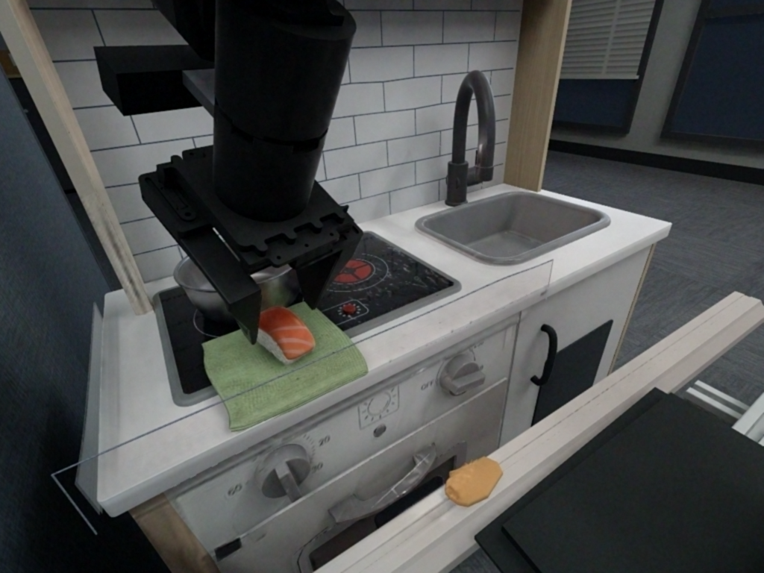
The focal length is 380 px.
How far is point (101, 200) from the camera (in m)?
0.32
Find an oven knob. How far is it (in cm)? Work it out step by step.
Location: (288, 468)
Endpoints: (273, 498), (291, 444)
Size in pixels = √((291 − 273)² + (498 − 444)²) = 57 px
Actual size ≈ 4.2 cm
Distance from the camera = focal length × actual size / size in pixels = 380 × 4.2 / 57 = 28.0 cm
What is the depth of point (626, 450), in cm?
21.4
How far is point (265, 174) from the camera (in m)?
0.19
